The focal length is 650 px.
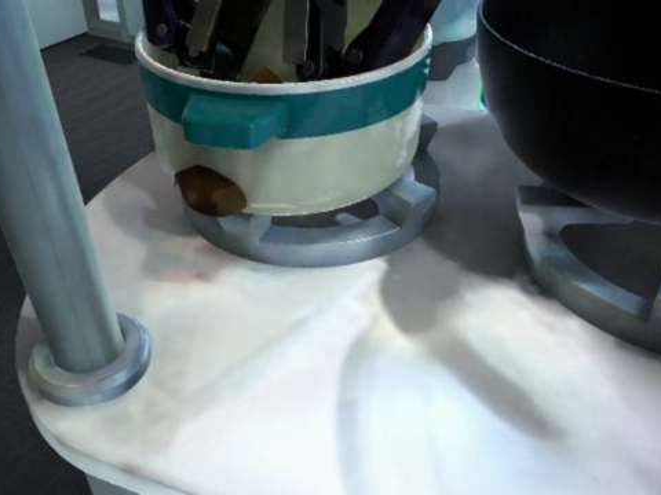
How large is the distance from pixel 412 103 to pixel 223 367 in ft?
0.41

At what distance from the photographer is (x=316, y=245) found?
276 millimetres

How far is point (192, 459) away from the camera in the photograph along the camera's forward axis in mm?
202

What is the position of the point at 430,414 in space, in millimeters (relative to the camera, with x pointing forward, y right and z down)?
(219, 33, 56)

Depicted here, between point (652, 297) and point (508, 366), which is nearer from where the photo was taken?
point (508, 366)

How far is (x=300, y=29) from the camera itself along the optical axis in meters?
0.24

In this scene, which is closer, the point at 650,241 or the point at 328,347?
the point at 328,347

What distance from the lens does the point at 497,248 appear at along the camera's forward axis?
0.29 metres

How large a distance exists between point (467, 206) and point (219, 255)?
124mm

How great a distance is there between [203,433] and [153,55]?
0.17m

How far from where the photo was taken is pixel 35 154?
16.9 centimetres

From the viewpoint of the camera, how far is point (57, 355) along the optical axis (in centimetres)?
21.6

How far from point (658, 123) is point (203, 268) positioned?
181 millimetres

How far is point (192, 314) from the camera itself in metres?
0.26

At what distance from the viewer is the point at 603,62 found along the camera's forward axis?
345 mm

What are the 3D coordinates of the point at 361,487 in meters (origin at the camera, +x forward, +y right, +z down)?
(0.196, 0.009, 0.073)

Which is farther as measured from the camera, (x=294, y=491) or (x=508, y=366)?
(x=508, y=366)
